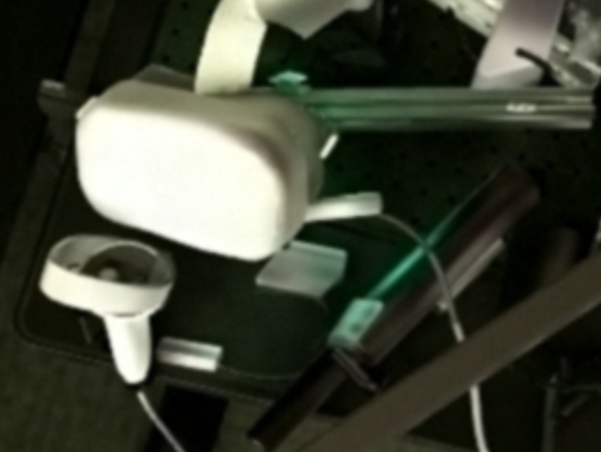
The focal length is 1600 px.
Q: Not the pixel distance, the real one: how far is the white vr controller seen at <131, 276> from the white vr headset seen at <143, 134>?
A: ~0.13 metres
Q: Looking at this photo, would you say the point at <58, 37> is nearer to the camera than the white vr headset seen at <143, 134>? Write 1 for yes and 0 for no.
A: 0
Q: What distance separates the white vr controller seen at <131, 276> from the camera?
A: ~1.14 metres
